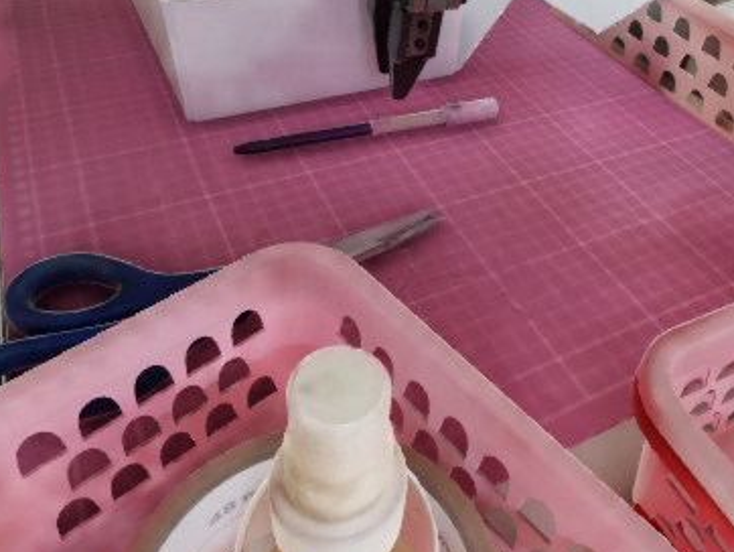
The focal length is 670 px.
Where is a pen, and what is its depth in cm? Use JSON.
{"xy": [327, 136], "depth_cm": 36.2}
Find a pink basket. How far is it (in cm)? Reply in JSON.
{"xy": [666, 502], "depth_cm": 20.1}
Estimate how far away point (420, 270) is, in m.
0.302
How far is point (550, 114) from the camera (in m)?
0.413
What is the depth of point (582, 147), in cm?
39.0
